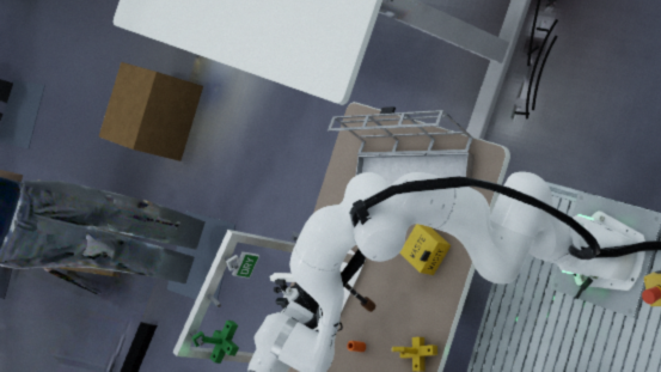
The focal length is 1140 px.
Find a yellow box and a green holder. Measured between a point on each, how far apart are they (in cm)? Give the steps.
Yellow box: at (423, 243), depth ≈ 290.3 cm
Green holder: at (226, 339), depth ≈ 283.6 cm
Offset across the image ≈ 54.4 cm
Depth offset = 290.3 - 283.6 = 6.7 cm
Distance = √(offset across the image² + depth offset²) = √(54.4² + 6.7²) = 54.8 cm
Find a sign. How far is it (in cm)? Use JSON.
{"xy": [246, 258], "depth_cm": 278.6}
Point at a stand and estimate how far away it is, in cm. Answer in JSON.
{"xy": [185, 341], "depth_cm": 280.7}
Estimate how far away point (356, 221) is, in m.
2.386
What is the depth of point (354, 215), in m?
2.375
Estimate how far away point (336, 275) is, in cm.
248.2
